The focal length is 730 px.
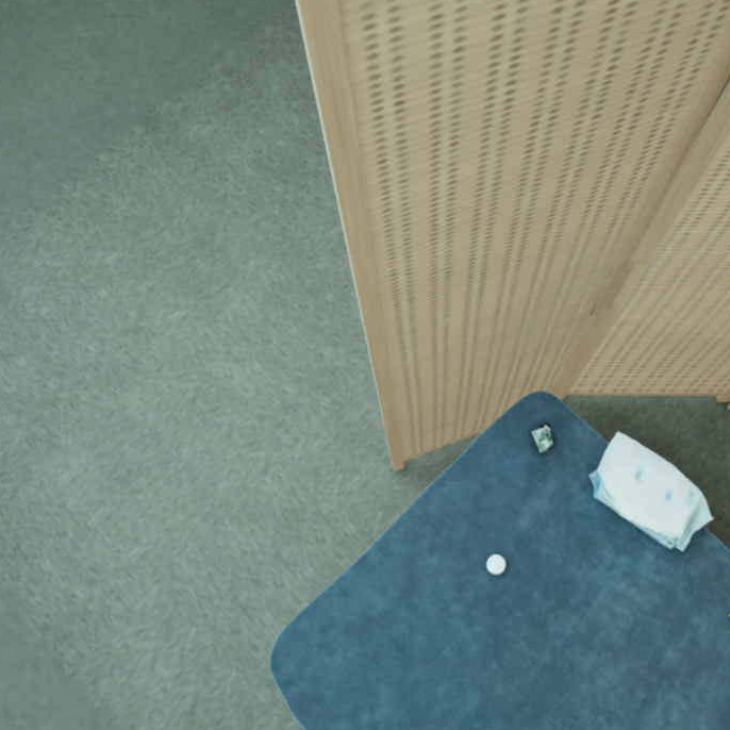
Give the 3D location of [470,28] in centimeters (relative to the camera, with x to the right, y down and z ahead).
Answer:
(10.3, -32.7, 70.1)

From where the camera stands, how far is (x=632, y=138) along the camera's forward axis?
0.973 meters

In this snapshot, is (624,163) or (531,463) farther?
(531,463)

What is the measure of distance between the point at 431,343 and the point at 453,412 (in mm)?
488

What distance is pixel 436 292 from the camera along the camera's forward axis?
1191 millimetres

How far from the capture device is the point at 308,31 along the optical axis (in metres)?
0.640

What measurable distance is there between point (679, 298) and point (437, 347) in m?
0.527

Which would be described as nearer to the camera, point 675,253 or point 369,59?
point 369,59

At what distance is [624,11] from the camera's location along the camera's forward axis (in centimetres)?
74.7

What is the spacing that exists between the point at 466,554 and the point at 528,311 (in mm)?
473

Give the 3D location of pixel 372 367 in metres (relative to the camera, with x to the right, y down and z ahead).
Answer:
(0.017, 0.004, 1.377)

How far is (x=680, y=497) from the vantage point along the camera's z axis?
122.3cm

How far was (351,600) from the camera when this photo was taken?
4.146 feet

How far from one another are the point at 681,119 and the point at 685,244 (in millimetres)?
350

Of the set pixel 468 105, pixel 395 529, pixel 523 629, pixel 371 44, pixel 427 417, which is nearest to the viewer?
pixel 371 44

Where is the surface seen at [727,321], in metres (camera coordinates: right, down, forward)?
(0.809, -0.096, 1.582)

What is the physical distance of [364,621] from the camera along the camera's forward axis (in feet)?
4.098

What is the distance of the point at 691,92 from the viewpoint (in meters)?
0.919

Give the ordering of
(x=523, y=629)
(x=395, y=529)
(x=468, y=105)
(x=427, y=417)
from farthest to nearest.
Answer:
(x=427, y=417) → (x=395, y=529) → (x=523, y=629) → (x=468, y=105)

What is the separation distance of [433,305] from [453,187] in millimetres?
323

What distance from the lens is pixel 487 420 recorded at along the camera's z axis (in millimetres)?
2013

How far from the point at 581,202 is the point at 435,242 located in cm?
23.9

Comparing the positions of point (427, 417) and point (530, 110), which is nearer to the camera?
point (530, 110)
